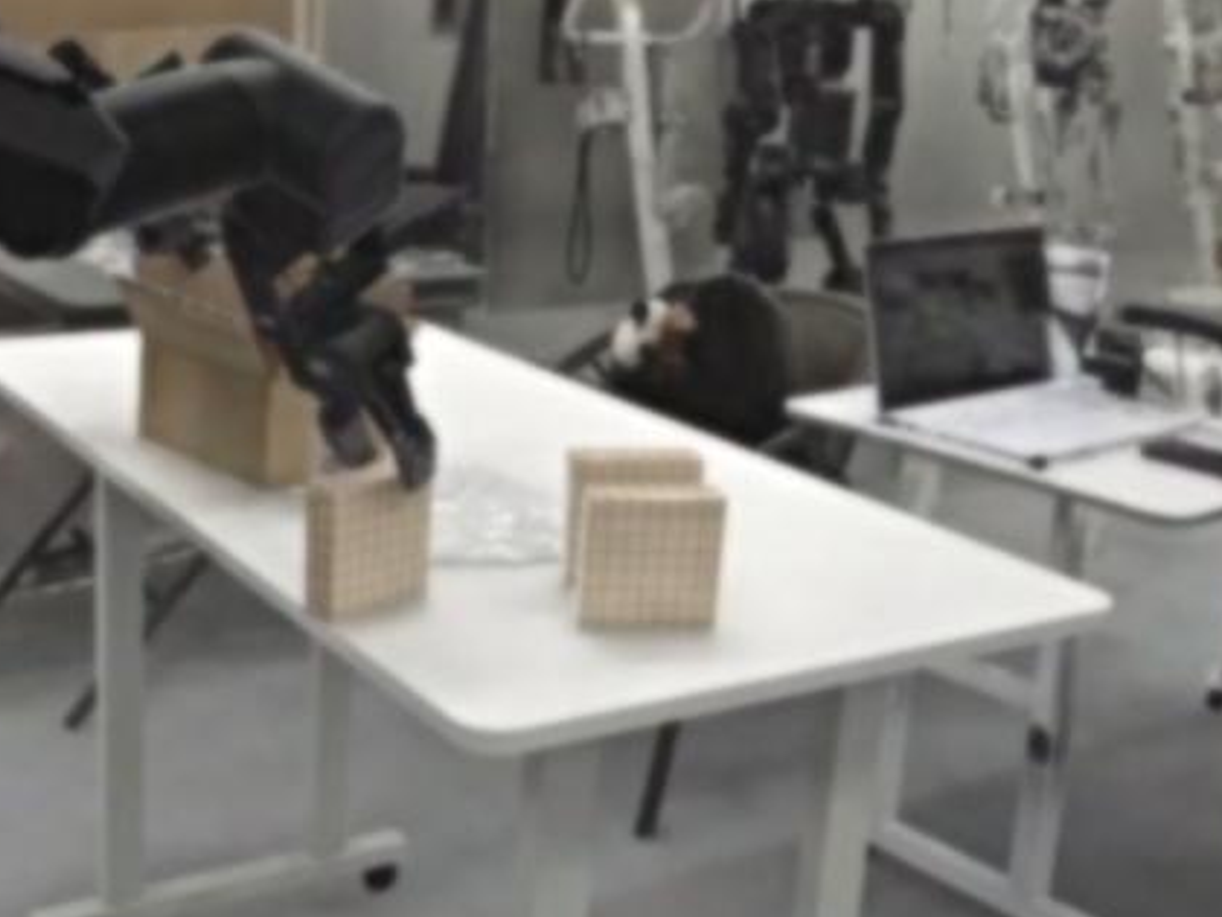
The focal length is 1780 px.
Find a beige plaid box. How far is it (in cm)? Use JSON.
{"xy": [368, 551], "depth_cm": 128.5}
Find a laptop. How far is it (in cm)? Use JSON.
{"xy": [981, 342], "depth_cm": 245.4}
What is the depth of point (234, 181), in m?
1.049
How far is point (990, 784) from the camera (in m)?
2.852
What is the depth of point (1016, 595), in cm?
141.2
